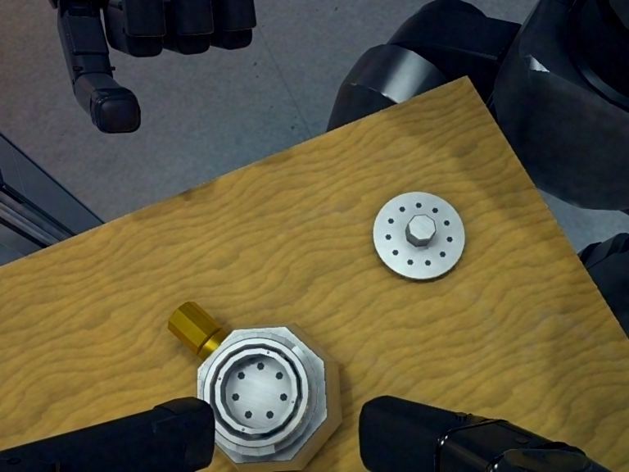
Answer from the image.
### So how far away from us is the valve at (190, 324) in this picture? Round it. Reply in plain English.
Around 22 centimetres.

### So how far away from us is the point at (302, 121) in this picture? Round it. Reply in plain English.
The point at (302, 121) sits about 116 centimetres away.

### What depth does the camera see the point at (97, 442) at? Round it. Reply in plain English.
The depth is 12 centimetres.

